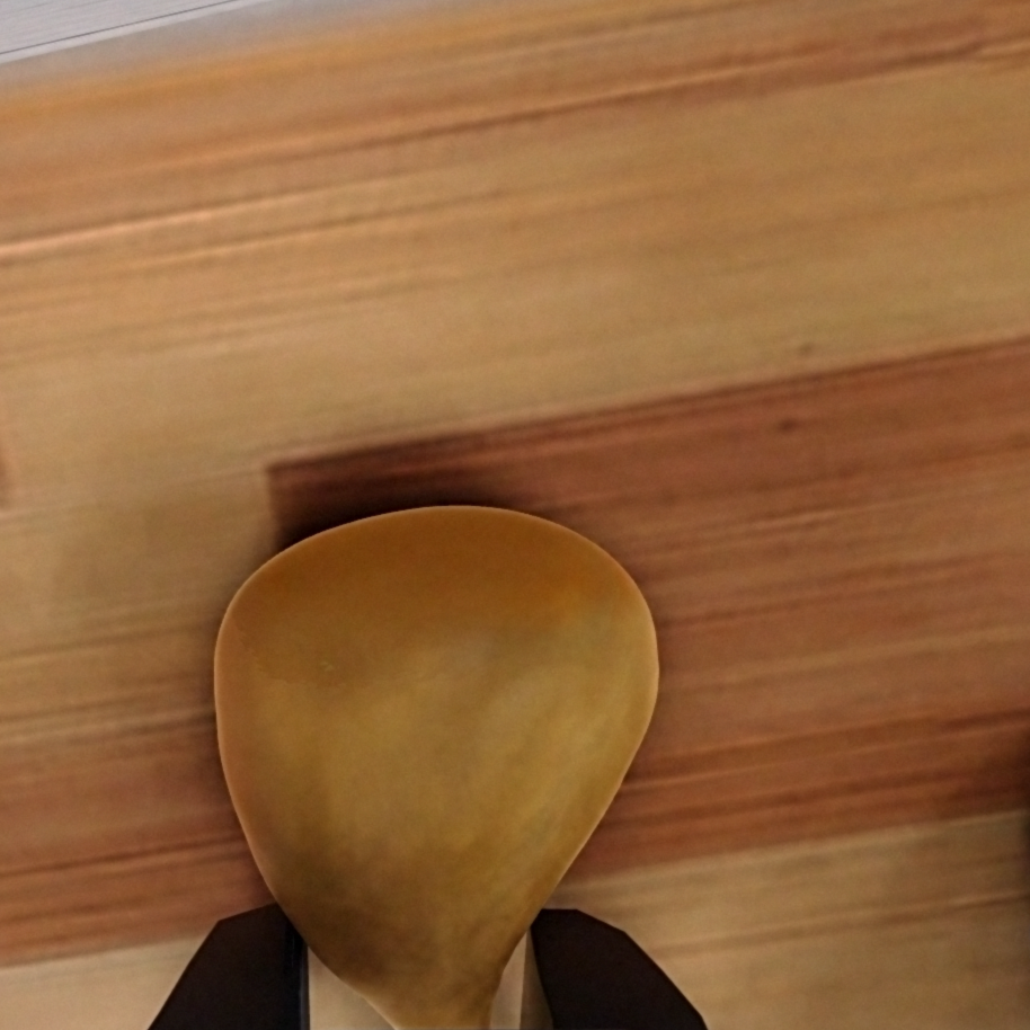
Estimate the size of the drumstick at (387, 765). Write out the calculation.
Actual size ≈ 5.1 cm
Opposite edges: (299, 934), (520, 512)
Apparent size = √((520 - 299)² + (934 - 512)²) = 476 px
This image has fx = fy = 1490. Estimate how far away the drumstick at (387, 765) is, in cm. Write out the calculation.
Depth = focal length · actual size / apparent size = 1490 · 5.1 / 476 = 16.0 cm
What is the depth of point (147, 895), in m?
0.19
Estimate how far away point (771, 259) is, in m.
0.17
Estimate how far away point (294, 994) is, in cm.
15.6
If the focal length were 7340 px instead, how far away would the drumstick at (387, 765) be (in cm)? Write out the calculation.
Depth = focal length · actual size / apparent size = 7340 · 5.1 / 476 = 78.6 cm
